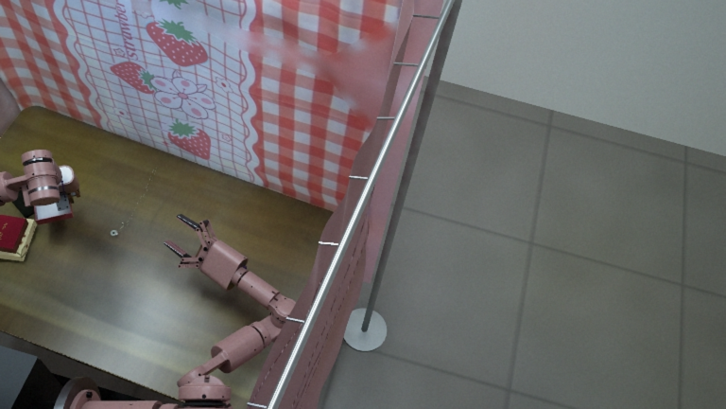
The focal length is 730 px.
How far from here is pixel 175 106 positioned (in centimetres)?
177.8

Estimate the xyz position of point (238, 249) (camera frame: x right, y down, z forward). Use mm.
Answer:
(-318, 115, 1866)

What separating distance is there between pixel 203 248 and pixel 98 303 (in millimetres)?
319

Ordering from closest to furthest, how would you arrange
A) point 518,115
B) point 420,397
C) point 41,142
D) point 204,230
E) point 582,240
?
point 204,230, point 41,142, point 420,397, point 582,240, point 518,115

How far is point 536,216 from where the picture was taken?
9.502ft

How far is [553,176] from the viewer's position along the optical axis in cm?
300.6

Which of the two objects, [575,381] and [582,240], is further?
[582,240]

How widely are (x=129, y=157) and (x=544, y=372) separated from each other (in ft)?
5.16

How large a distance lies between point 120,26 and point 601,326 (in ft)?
6.46

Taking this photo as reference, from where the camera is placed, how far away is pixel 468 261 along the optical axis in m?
2.76

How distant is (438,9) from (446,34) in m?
0.06

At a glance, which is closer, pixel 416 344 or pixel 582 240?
pixel 416 344

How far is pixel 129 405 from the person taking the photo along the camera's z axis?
1.17 m

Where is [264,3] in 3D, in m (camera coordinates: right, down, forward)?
(-0.190, -0.386, 1.398)

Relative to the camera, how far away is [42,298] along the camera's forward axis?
1.75 metres

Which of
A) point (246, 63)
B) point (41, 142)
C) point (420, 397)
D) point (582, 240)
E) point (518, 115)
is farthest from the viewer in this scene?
point (518, 115)

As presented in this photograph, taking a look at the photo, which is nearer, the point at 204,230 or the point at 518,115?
the point at 204,230

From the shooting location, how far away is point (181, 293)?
1.79 metres

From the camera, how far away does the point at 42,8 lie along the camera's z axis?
160.3 cm

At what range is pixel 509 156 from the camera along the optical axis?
303.6cm

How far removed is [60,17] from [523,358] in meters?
1.84

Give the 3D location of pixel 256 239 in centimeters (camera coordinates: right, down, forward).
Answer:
(-27.5, 8.9, 188.6)

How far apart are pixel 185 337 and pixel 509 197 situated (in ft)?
5.26
